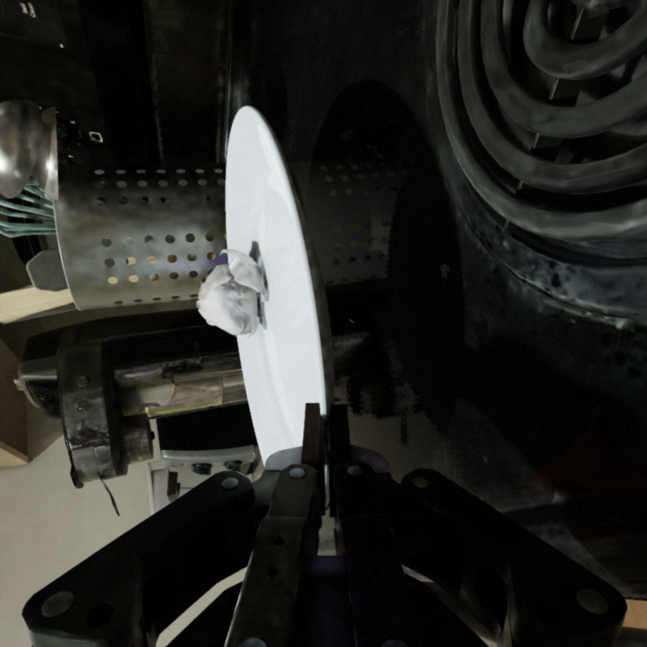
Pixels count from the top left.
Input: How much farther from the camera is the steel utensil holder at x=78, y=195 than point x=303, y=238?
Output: 19.1 centimeters
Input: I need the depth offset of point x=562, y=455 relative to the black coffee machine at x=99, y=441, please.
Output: -48.5 centimeters
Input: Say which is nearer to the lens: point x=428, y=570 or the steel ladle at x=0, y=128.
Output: point x=428, y=570
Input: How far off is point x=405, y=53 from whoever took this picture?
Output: 22.3 centimeters
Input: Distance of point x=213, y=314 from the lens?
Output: 32.2 centimeters
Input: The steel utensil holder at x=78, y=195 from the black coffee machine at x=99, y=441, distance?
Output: 39.2 centimeters
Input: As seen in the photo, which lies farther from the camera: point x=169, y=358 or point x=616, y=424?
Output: point x=169, y=358
